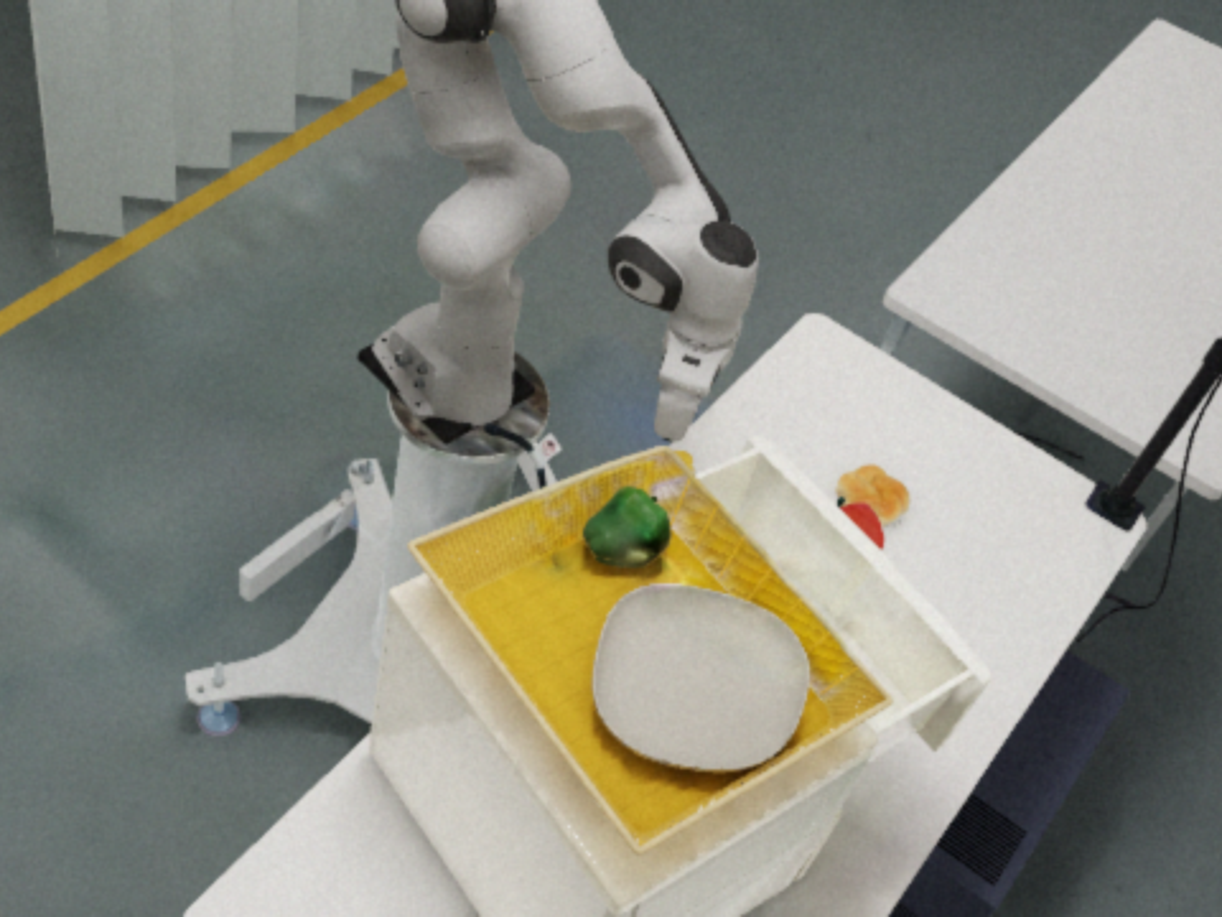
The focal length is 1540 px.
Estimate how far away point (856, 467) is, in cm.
226.7
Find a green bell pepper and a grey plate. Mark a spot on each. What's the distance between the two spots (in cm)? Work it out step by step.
Green bell pepper: pixel (607, 536), depth ≈ 162.0 cm
Grey plate: pixel (703, 701), depth ≈ 155.3 cm
Offset in the image plane ≈ 18.8 cm
Depth offset = 162.0 − 155.3 = 6.7 cm
Straight-line distance = √(offset in the image plane² + depth offset²) = √(18.8² + 6.7²) = 20.0 cm
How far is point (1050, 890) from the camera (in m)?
2.700
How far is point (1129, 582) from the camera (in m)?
3.186
